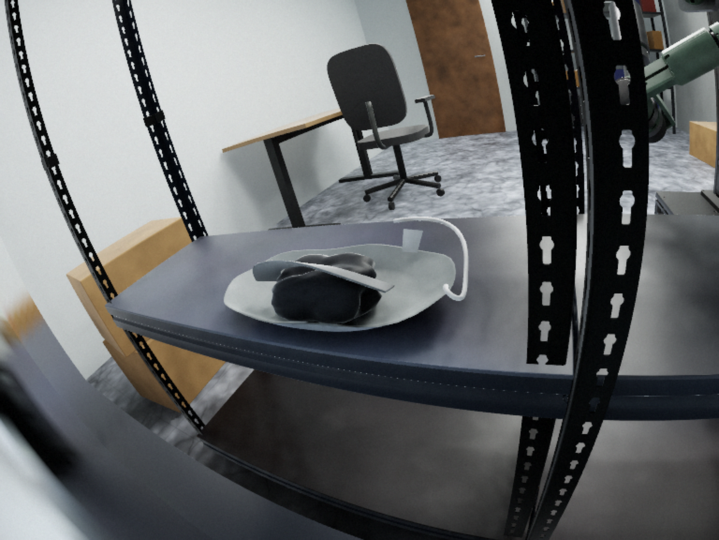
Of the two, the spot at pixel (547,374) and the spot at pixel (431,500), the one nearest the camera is the spot at pixel (547,374).
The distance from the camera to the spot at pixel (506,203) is 206 centimetres.
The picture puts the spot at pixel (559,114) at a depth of 18 centimetres.
